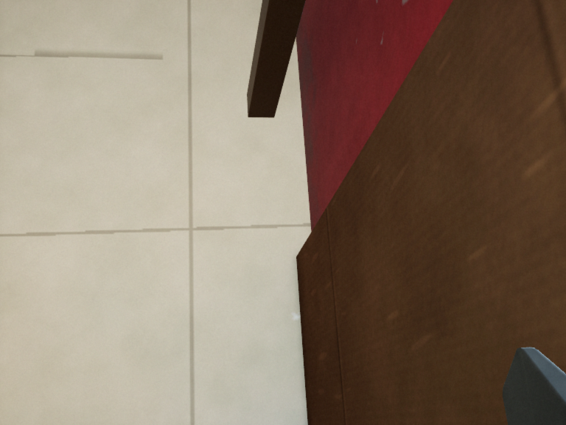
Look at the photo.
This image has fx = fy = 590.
Which one is closer to the lens, the surface at (124, 16) or the surface at (514, 175), in this image?
the surface at (514, 175)
Which one is closer to the lens, the surface at (348, 47) or the surface at (219, 217), in this image?
the surface at (348, 47)
Which one is closer to the lens, the surface at (208, 63) or the surface at (274, 53), in this image?
the surface at (274, 53)
How much distance separates the camera from the surface at (176, 406)? A rough figure will do.
32 in
